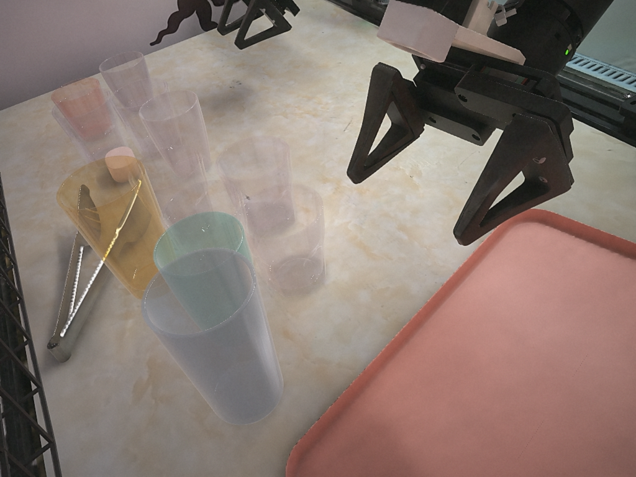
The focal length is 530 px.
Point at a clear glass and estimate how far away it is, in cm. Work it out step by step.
Position in the image: (286, 249)
Endpoints: (270, 186), (313, 290)
Size in pixels = √((313 − 270)² + (290 − 186)²) = 113 px
Physical size ≈ 11.3 cm
Distance = focal length × physical size / size in pixels = 530 × 11.3 / 113 = 53.0 cm
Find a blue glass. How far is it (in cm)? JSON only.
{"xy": [230, 371], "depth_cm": 38.5}
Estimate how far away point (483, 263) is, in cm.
53.1
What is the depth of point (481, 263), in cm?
53.1
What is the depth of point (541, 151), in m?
0.294
